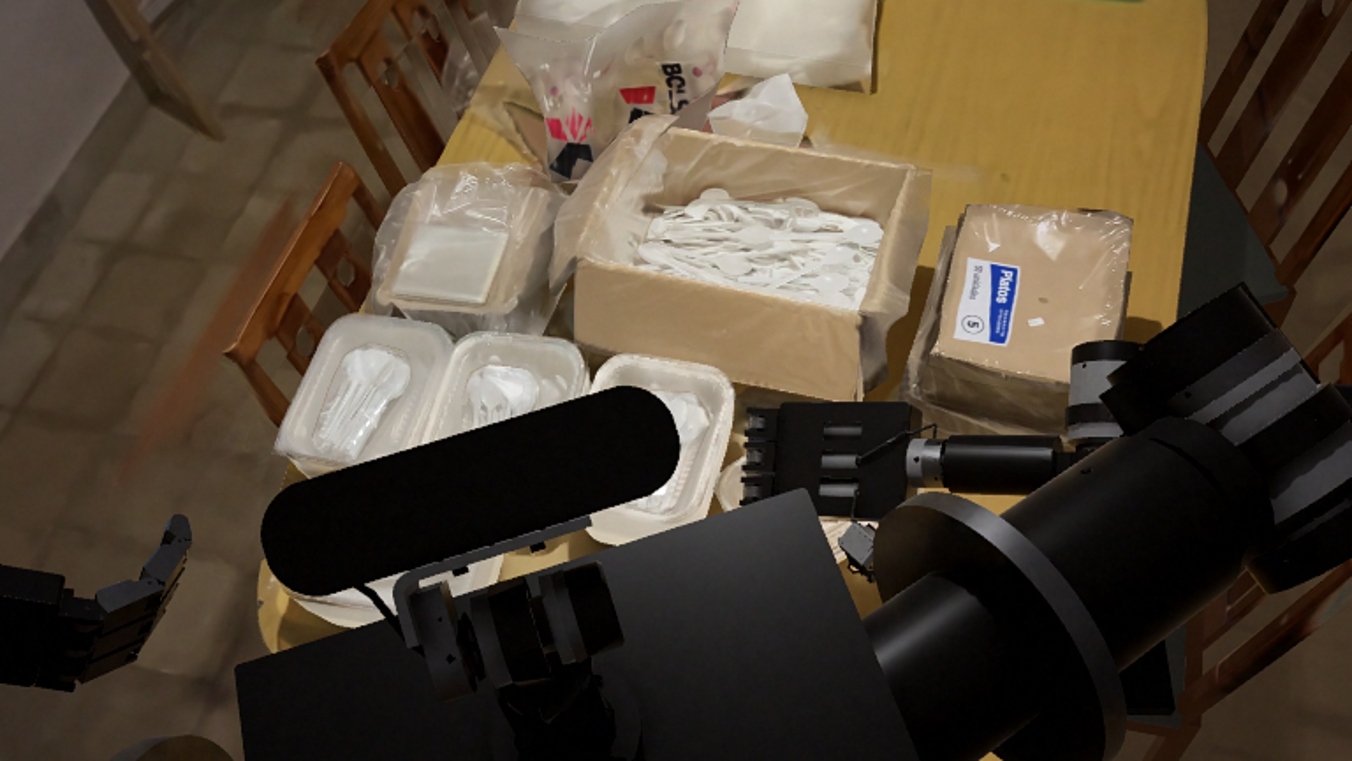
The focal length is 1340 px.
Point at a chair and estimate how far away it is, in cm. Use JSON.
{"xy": [374, 44], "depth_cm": 170.3}
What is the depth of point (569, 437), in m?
0.49
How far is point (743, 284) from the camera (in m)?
1.45
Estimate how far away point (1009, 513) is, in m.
0.71
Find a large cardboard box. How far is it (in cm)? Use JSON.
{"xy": [803, 351], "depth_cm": 133.9}
